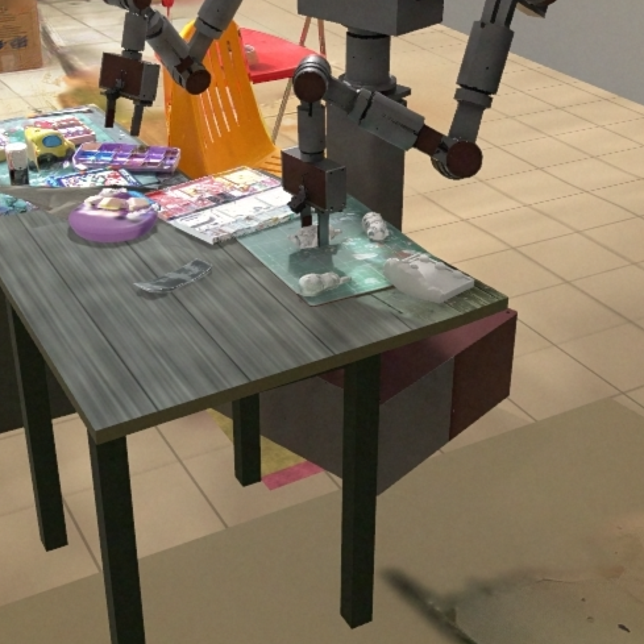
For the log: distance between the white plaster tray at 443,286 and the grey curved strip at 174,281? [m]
0.49 meters or so.
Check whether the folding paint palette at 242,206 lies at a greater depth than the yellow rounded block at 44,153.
No.
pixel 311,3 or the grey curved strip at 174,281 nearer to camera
The grey curved strip at 174,281 is closer to the camera.
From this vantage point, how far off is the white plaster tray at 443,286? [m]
The camera is 1.96 meters from the white plaster tray at 443,286.
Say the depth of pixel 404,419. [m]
Maybe 2.53 meters.
